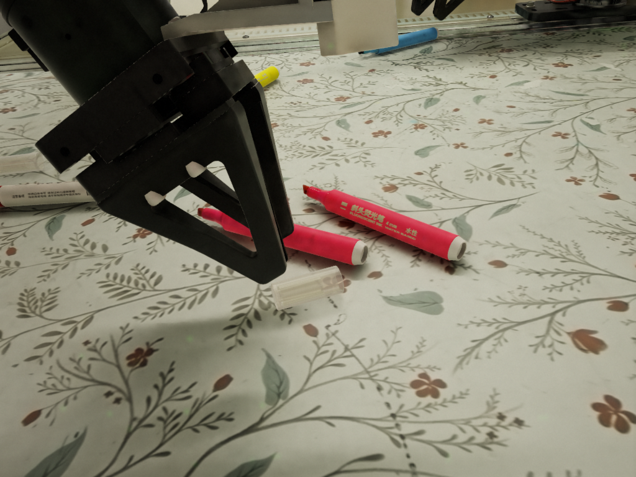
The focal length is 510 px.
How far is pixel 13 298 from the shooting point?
0.297m

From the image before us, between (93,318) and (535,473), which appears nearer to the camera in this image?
(535,473)

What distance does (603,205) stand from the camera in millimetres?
331

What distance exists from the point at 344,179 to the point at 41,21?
232mm

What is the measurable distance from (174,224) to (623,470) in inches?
7.73

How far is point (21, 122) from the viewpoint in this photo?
0.533 meters

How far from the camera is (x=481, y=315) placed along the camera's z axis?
0.849 feet

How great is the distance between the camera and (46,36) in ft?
0.630

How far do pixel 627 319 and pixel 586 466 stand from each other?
0.089 meters

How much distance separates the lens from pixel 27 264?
0.324m

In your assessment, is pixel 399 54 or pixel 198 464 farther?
pixel 399 54

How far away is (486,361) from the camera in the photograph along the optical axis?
0.235 metres

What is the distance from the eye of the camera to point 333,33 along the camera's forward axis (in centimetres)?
19.8

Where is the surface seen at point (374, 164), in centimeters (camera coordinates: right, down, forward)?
(4.4, -5.7, 39.9)

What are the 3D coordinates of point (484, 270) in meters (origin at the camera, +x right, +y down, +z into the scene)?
(0.093, 0.018, 0.287)

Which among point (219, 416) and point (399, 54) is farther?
point (399, 54)

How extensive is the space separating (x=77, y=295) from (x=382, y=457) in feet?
0.643
